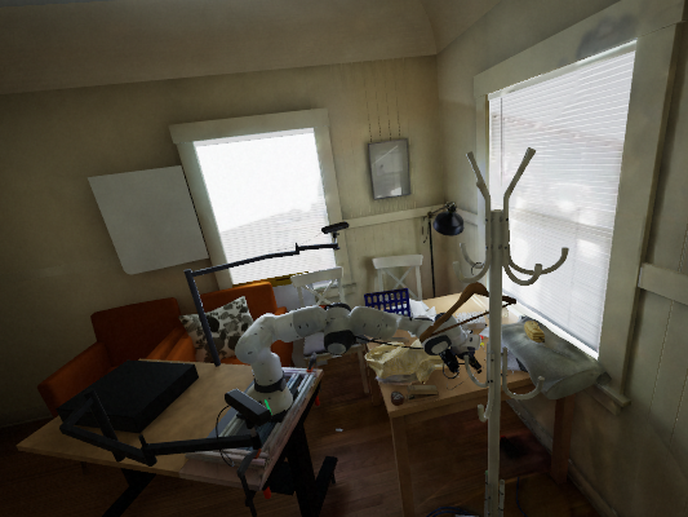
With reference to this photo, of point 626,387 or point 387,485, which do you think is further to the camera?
point 387,485

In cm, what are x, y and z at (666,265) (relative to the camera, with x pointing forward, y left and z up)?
(94.5, -105.7, -2.3)

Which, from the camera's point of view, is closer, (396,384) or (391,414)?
(391,414)

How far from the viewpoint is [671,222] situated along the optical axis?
2.983 ft

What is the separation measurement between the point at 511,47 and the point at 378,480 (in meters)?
2.414

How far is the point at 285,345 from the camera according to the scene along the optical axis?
8.180ft

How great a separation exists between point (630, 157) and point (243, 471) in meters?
1.679

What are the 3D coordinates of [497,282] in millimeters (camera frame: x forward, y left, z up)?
(894, -456, -70)

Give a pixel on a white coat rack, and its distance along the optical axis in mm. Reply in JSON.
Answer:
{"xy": [497, 233], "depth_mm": 851}

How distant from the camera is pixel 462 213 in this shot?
232.4 cm

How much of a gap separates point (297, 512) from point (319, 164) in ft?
7.289

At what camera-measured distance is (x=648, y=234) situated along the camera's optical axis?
0.984 metres

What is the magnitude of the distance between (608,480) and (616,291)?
0.926 m

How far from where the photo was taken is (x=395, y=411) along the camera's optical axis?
1291 millimetres

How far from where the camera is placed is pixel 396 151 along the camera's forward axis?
8.224ft

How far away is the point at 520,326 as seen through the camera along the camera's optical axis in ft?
5.035

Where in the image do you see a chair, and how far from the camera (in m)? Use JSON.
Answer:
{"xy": [298, 283], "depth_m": 2.562}

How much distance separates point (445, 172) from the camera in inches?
99.63

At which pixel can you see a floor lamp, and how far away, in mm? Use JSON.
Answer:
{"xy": [440, 222], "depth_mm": 2006}

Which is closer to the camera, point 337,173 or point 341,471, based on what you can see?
point 341,471
